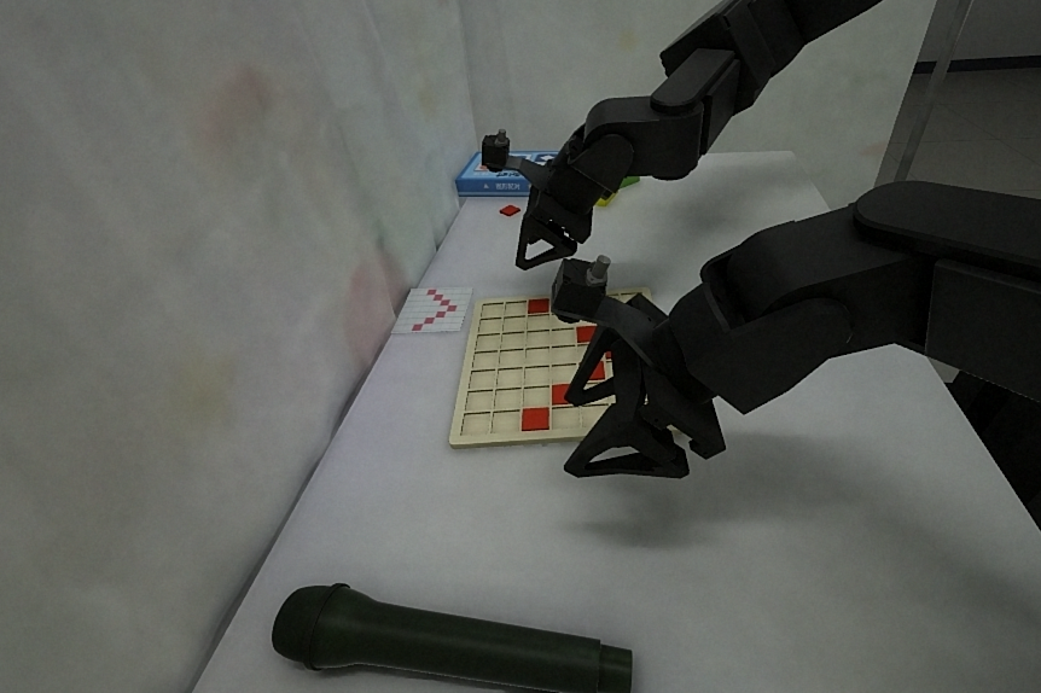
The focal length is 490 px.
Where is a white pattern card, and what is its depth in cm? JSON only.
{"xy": [422, 313], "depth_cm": 63.4}
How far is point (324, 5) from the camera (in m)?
0.540
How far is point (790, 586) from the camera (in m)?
0.355
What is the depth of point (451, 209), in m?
0.836
